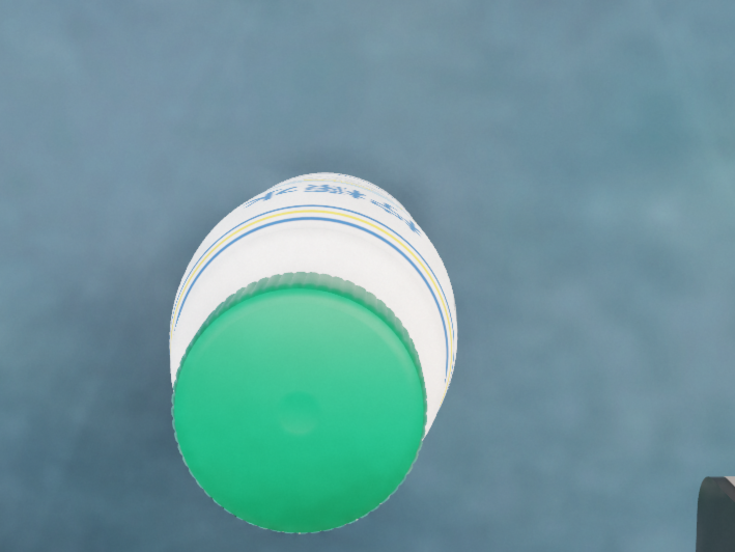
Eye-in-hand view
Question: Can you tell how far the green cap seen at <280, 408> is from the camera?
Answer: 7.7 inches

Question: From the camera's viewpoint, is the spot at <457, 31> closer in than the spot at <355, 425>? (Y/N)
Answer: N

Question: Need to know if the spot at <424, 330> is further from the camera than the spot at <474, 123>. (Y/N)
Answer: N

